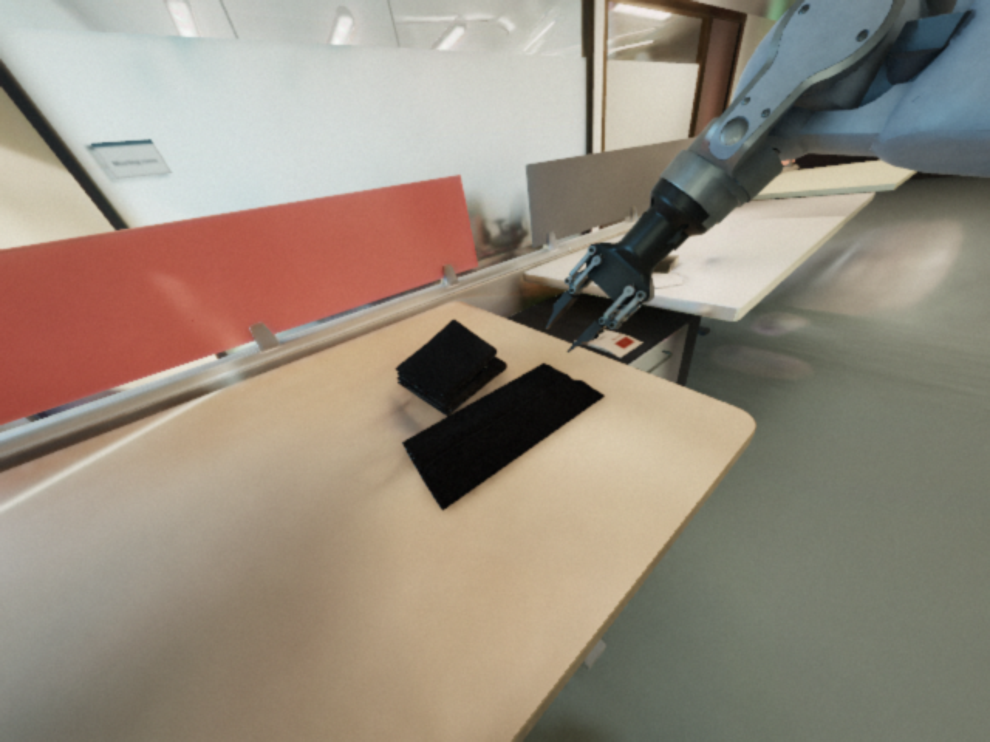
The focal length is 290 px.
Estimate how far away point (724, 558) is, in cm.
87.9
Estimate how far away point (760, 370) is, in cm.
156.0
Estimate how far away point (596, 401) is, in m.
0.471
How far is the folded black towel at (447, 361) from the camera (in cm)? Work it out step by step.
Actual size ≈ 15.8 cm
Edges: (416, 387), (477, 336)
Apparent size = √((477 − 416)² + (387 − 336)²) = 80 px
Distance = focal length × actual size / apparent size = 290 × 15.8 / 80 = 57.3 cm
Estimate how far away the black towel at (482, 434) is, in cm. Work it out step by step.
Actual size ≈ 30.6 cm
Edges: (421, 477), (567, 375)
Apparent size = √((567 − 421)² + (477 − 375)²) = 178 px
Distance = focal length × actual size / apparent size = 290 × 30.6 / 178 = 49.9 cm
